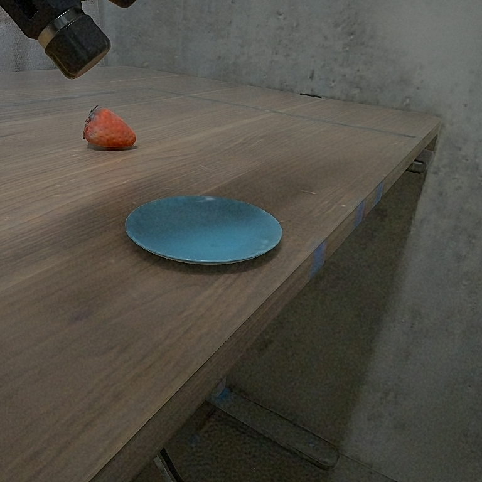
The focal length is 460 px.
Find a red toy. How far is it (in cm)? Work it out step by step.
Pixel: (114, 132)
Edge pixels: (86, 119), (133, 143)
Size in the image = √((133 − 86)² + (143 − 119)²) = 53 px
Real size ≈ 5.0 cm
Distance = focal length × real size / size in the image = 460 × 5.0 / 53 = 43.4 cm
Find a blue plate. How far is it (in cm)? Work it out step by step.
Pixel: (166, 230)
Edge pixels: (125, 230), (281, 230)
Size in the image = 281 − 125 = 156 px
Real size ≈ 9.9 cm
Distance = focal length × real size / size in the image = 460 × 9.9 / 156 = 29.2 cm
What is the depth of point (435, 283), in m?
0.91
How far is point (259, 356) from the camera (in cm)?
121.4
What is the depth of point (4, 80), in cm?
77.2
